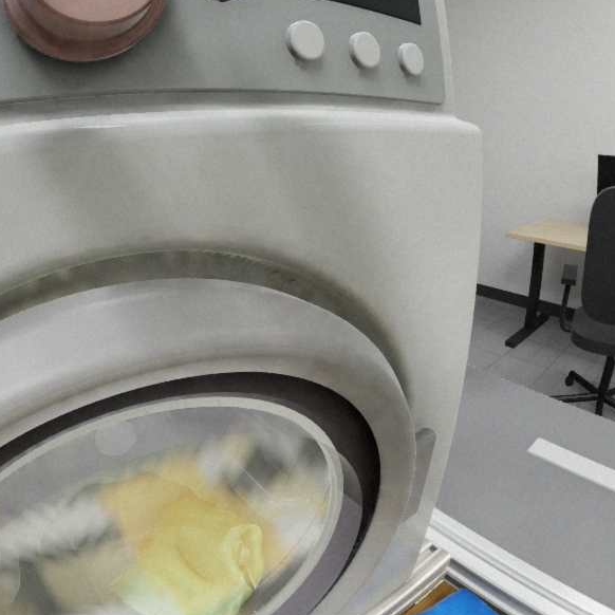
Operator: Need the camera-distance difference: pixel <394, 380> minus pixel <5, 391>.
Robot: 8.6 centimetres.
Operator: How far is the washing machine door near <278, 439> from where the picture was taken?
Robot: 15.8 centimetres.
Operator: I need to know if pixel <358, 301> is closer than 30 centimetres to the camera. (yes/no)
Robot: Yes.
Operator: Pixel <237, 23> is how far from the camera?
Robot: 11.9 centimetres.
